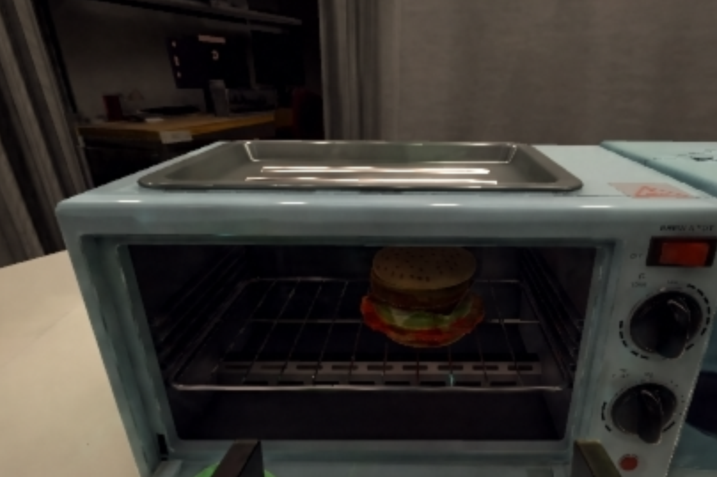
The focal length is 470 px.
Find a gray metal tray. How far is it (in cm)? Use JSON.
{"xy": [512, 169], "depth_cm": 33.5}
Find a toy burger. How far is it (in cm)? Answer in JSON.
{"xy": [439, 298], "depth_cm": 28.7}
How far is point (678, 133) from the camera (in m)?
0.92
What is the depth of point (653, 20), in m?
0.88
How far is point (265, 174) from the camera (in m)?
0.31
